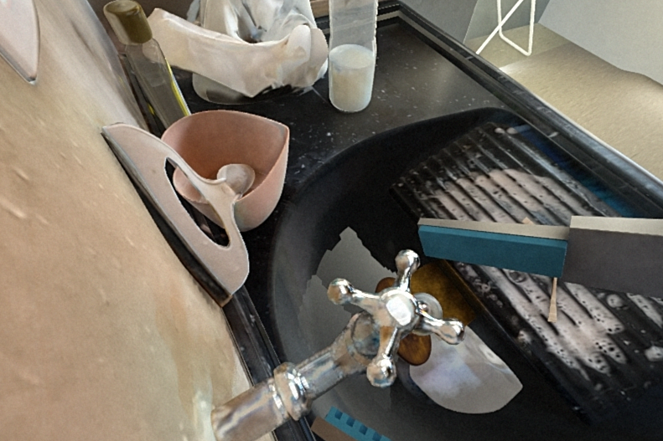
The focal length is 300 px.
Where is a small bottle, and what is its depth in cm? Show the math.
Pixel: (156, 91)
Edges: (142, 88), (172, 73)
Size in pixels = sqrt((172 - 142)^2 + (88 - 73)^2) = 34 px
Actual size: about 3.3 cm
Depth = focal length * actual size / size in pixels = 300 * 3.3 / 34 = 29.1 cm
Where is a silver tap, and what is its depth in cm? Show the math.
Pixel: (287, 388)
Edges: (282, 363), (311, 406)
Size in pixels = sqrt((311 - 282)^2 + (406 - 363)^2) = 52 px
Actual size: about 2.3 cm
Depth = focal length * actual size / size in pixels = 300 * 2.3 / 52 = 13.3 cm
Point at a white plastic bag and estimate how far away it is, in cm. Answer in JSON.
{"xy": [228, 57], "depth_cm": 35.7}
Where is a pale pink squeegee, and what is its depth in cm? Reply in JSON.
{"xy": [201, 257], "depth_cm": 21.7}
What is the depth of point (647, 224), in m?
0.08
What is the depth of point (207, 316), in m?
0.21
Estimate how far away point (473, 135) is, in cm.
47.6
